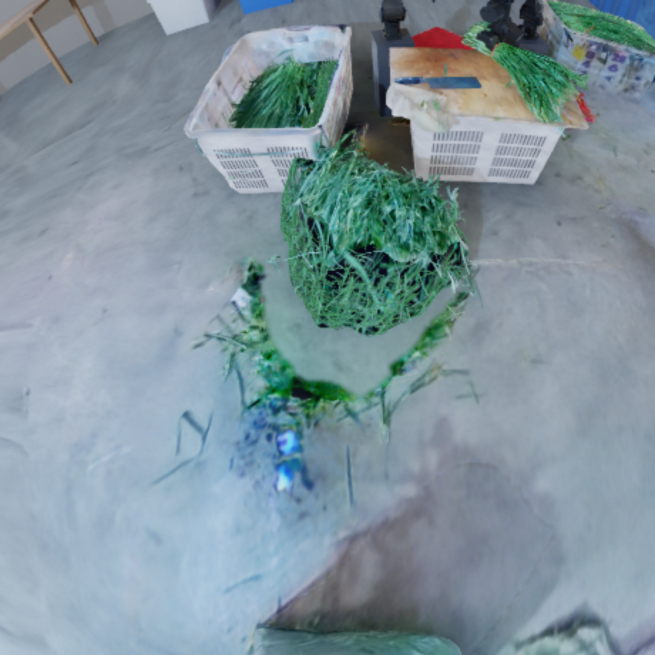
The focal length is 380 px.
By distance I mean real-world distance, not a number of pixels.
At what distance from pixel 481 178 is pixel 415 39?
2.423 ft

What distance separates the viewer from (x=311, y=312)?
114.4 cm

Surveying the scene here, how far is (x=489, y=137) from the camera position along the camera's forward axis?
3.334ft

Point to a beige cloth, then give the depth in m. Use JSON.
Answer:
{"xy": [415, 103], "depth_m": 0.942}

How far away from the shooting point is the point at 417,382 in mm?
1050

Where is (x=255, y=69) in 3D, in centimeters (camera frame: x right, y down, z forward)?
(-33.7, -111.1, 138.2)

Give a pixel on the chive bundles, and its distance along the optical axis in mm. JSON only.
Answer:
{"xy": [574, 13], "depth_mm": 1103}

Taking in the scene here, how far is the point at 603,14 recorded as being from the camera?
1050 mm

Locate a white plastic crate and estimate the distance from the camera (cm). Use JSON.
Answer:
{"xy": [254, 47], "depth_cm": 129.6}

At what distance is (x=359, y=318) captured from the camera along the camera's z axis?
1.080 metres

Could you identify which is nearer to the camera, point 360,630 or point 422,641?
point 422,641

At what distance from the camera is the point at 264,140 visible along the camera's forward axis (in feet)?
3.443

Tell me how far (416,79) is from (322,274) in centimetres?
67.0

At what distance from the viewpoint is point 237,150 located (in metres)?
1.111

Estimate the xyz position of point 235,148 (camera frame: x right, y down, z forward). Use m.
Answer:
(-0.301, -0.561, 1.104)

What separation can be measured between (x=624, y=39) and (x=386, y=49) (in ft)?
3.993

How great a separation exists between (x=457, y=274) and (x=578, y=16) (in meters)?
1.528

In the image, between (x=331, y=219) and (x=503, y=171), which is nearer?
(x=331, y=219)

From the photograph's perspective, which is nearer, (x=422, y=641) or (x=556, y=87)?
(x=422, y=641)

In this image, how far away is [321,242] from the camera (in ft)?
3.294
